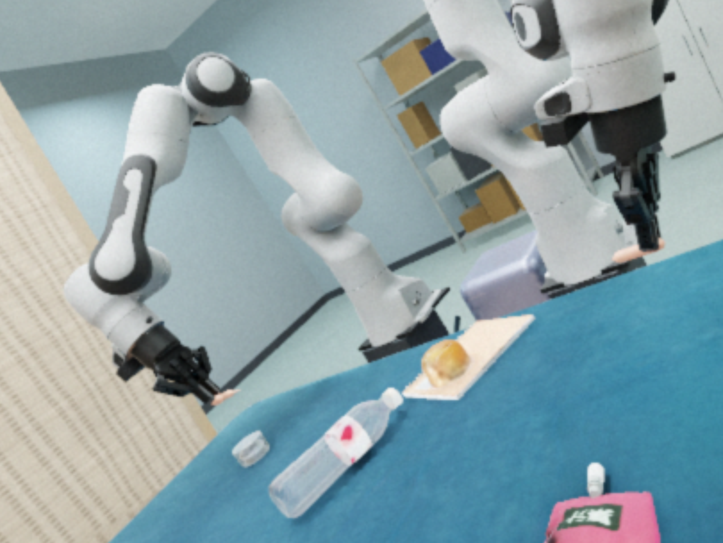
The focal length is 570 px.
What's the depth to the clear plastic bottle near [304, 492], in inches? Round it. Answer: 32
is the surface at [16, 429] nearer to camera compared to the golden-brown dome near [448, 354]
(Y/N) Answer: N
What distance is the tan spiral notebook near [486, 342] from the camera at, in inches? Round it. Answer: 38
Which is the more distant of the surface at [488, 422] and the surface at [168, 433]? Answer: surface at [168, 433]
how far away is the surface at [607, 354] from the camera in this shot
Give it in inches. Round it. Answer: 28
So which is further, the surface at [318, 236] or the surface at [170, 522]? Answer: surface at [318, 236]
What's the range from the camera to the surface at [415, 361], in inches? Round it. Answer: 43
